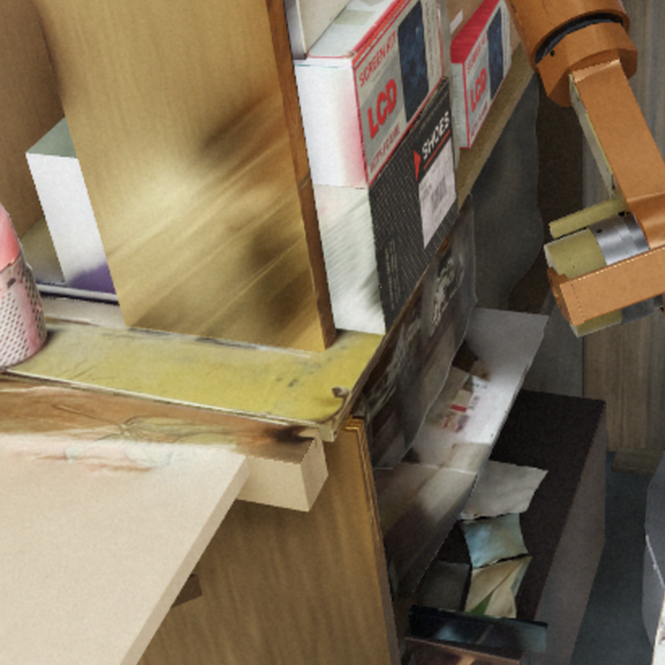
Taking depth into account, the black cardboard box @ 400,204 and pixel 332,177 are 79 millimeters apart.
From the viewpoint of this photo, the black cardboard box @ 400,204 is 974 millimeters away.
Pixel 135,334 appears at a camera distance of 1029 millimeters.
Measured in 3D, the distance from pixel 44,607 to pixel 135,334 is 283 millimeters.
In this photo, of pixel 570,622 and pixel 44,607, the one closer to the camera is pixel 44,607.
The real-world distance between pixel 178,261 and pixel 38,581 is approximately 271 millimeters.
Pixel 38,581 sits 824 millimeters from the camera.
